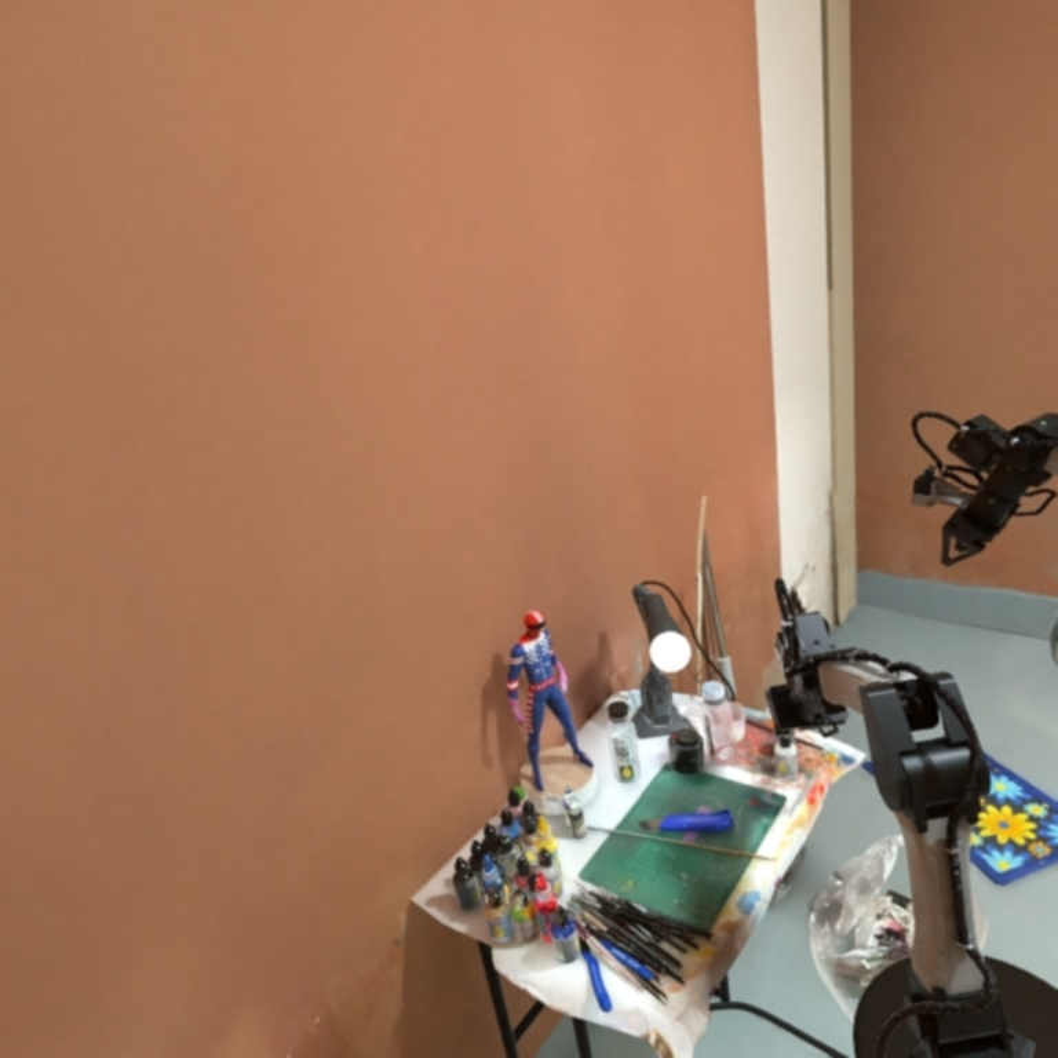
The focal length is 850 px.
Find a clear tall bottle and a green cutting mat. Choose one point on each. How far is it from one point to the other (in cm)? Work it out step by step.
Clear tall bottle: at (628, 751), depth ≈ 145.0 cm
Green cutting mat: at (649, 882), depth ≈ 127.2 cm
Difference across the image ≈ 15.0 cm
Depth difference = 145.0 - 127.2 = 17.8 cm
Straight-line distance = √(difference across the image² + depth difference²) = √(15.0² + 17.8²) = 23.3 cm
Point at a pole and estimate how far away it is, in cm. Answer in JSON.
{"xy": [723, 668], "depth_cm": 200.8}
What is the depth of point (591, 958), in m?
1.160
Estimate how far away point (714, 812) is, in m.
1.382
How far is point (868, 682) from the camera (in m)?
0.922
